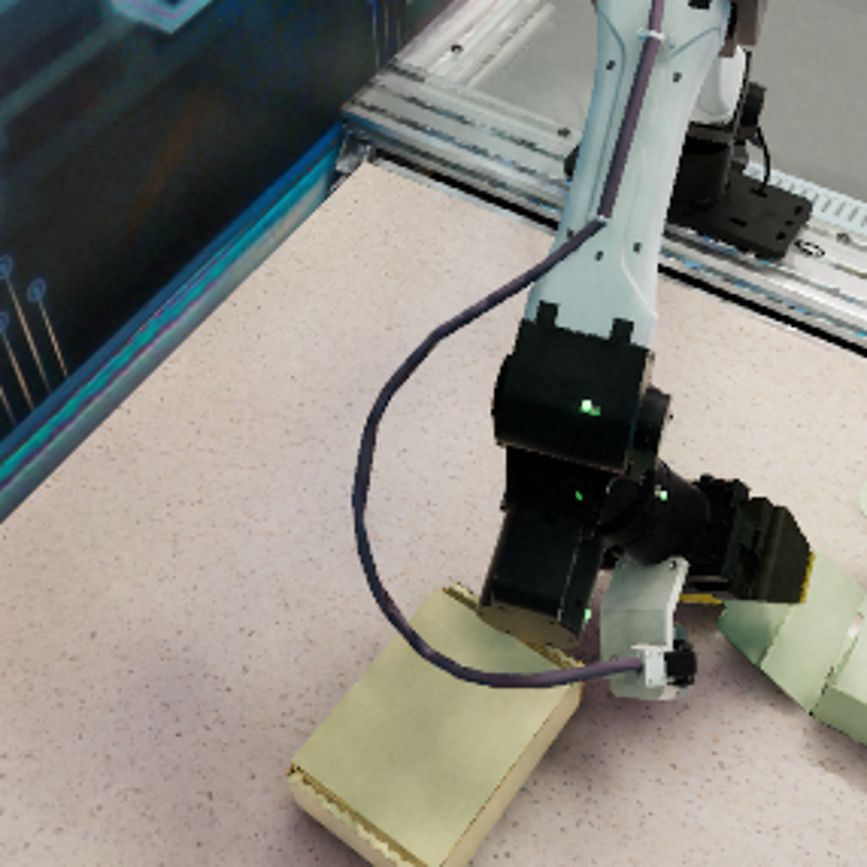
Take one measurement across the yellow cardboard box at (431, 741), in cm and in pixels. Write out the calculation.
Real span: about 11.1 cm
Opposite edges: (351, 686), (512, 798)
Span in pixels = sqrt((512 - 351)^2 + (798 - 686)^2) = 196 px
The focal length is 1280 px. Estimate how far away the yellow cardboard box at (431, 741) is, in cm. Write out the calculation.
Distance = focal length * real span / span in pixels = 1280 * 11.1 / 196 = 72.5 cm
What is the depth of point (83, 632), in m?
0.821
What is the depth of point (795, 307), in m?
1.025
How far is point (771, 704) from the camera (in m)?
0.779
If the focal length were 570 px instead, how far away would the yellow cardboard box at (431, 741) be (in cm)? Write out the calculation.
Distance = focal length * real span / span in pixels = 570 * 11.1 / 196 = 32.3 cm
